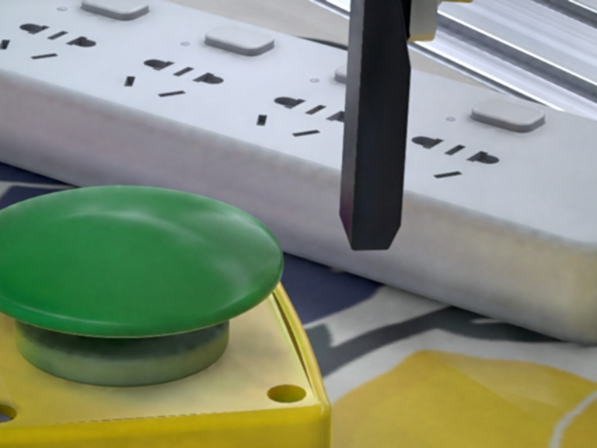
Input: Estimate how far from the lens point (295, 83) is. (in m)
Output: 0.84
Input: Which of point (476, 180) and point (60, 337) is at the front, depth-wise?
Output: point (60, 337)
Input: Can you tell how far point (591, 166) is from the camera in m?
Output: 0.80
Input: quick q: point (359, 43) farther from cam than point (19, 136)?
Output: Nope.
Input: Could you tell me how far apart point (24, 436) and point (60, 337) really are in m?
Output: 0.03
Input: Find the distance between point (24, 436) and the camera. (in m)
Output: 0.59
